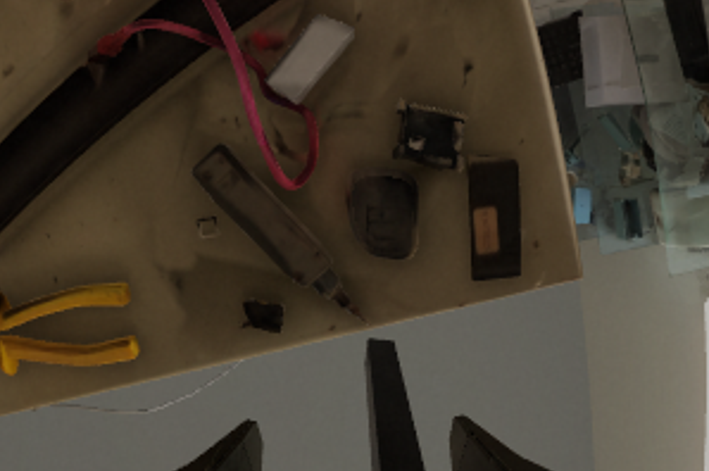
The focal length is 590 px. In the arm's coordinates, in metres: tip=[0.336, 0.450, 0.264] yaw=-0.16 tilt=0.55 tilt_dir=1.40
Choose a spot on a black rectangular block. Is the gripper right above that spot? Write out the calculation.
Black rectangular block: at (486, 224)
Where the gripper would land: (353, 264)
Gap right in the picture ≈ 0.084 m
Gap up in the picture ≈ 0.026 m
Picture right, in the arm's axes = (cos(yaw), sin(yaw)) = (cos(-0.16), sin(-0.16)) = (0.987, -0.159)
Picture up, in the arm's axes = (-sin(yaw), cos(yaw)) = (0.159, 0.987)
Move = gap right × picture right + gap up × picture up = 0.084 × (0.987, -0.159) + 0.026 × (0.159, 0.987) = (0.087, 0.012) m
New position = tip + move = (0.336, 0.450) + (0.087, 0.012) = (0.423, 0.462) m
Length of the move = √(0.087² + 0.012²) = 0.088 m
Lined up (within 0.02 m)? 0.088 ≥ 0.02, so no
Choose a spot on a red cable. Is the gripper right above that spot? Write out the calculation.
Red cable: at (105, 46)
Where the gripper would land: (353, 264)
Gap right in the picture ≈ -0.148 m
Gap up in the picture ≈ 0.145 m
Picture right, in the arm's axes = (cos(yaw), sin(yaw)) = (cos(-0.16), sin(-0.16)) = (0.987, -0.159)
Picture up, in the arm's axes = (-sin(yaw), cos(yaw)) = (0.159, 0.987)
Move = gap right × picture right + gap up × picture up = -0.148 × (0.987, -0.159) + 0.145 × (0.159, 0.987) = (-0.123, 0.167) m
New position = tip + move = (0.336, 0.450) + (-0.123, 0.167) = (0.213, 0.617) m
Length of the move = √((-0.123)² + 0.167²) = 0.207 m
Lined up (within 0.02 m)? 0.207 ≥ 0.02, so no
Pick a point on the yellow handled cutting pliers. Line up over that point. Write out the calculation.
Yellow handled cutting pliers: at (17, 350)
Where the gripper would land: (353, 264)
Gap right in the picture ≈ -0.235 m
Gap up in the picture ≈ -0.048 m
Picture right, in the arm's axes = (cos(yaw), sin(yaw)) = (cos(-0.16), sin(-0.16)) = (0.987, -0.159)
Picture up, in the arm's axes = (-sin(yaw), cos(yaw)) = (0.159, 0.987)
Move = gap right × picture right + gap up × picture up = -0.235 × (0.987, -0.159) + (-0.048) × (0.159, 0.987) = (-0.240, -0.010) m
New position = tip + move = (0.336, 0.450) + (-0.240, -0.010) = (0.096, 0.440) m
Length of the move = √((-0.240)² + (-0.010)²) = 0.240 m
Already lined up (within 0.02 m)? 0.240 ≥ 0.02, so no
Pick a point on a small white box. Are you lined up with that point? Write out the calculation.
Small white box: at (312, 41)
Where the gripper would land: (353, 264)
Gap right in the picture ≈ -0.021 m
Gap up in the picture ≈ 0.137 m
Picture right, in the arm's axes = (cos(yaw), sin(yaw)) = (cos(-0.16), sin(-0.16)) = (0.987, -0.159)
Picture up, in the arm's axes = (-sin(yaw), cos(yaw)) = (0.159, 0.987)
Move = gap right × picture right + gap up × picture up = -0.021 × (0.987, -0.159) + 0.137 × (0.159, 0.987) = (0.001, 0.139) m
New position = tip + move = (0.336, 0.450) + (0.001, 0.139) = (0.337, 0.589) m
Length of the move = √(0.001² + 0.139²) = 0.139 m
Lined up (within 0.02 m)? 0.139 ≥ 0.02, so no
